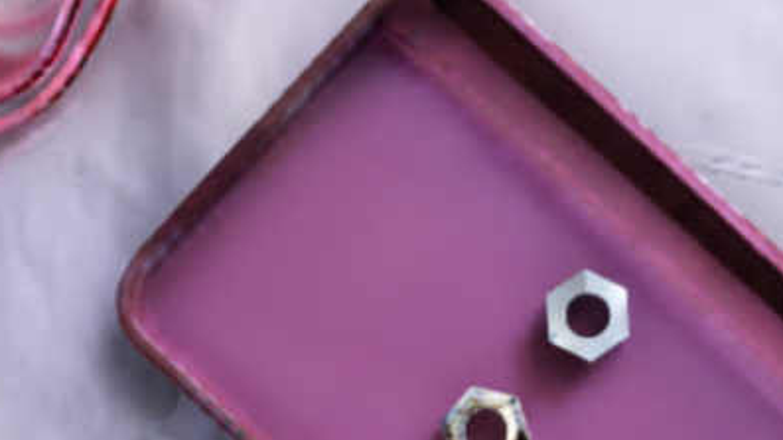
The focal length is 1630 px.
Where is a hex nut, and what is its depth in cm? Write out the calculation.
Location: (596, 287)
Opposite edges: (550, 340), (624, 290)
Size in the image = √((624 - 550)² + (340 - 290)²) = 89 px
True size ≈ 1.4 cm
Depth = focal length · true size / size in the image = 1630 · 1.4 / 89 = 25.6 cm
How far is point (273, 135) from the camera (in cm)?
27.3
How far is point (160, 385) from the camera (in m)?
0.273
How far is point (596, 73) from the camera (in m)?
0.280
